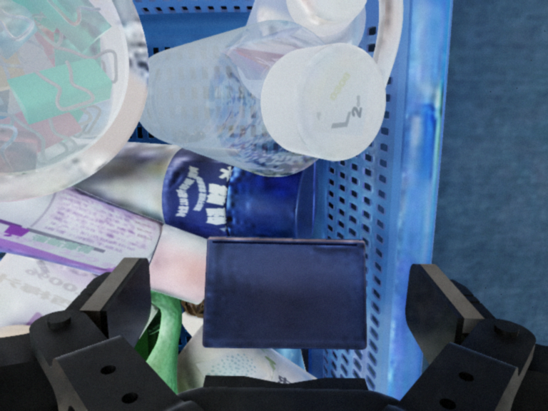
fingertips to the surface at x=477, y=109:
13.1 centimeters right, then 4.8 centimeters up, then 15.3 centimeters forward
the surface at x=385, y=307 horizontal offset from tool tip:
5.4 centimeters right
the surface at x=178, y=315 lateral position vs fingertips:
5.5 centimeters left
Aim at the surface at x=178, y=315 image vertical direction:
down
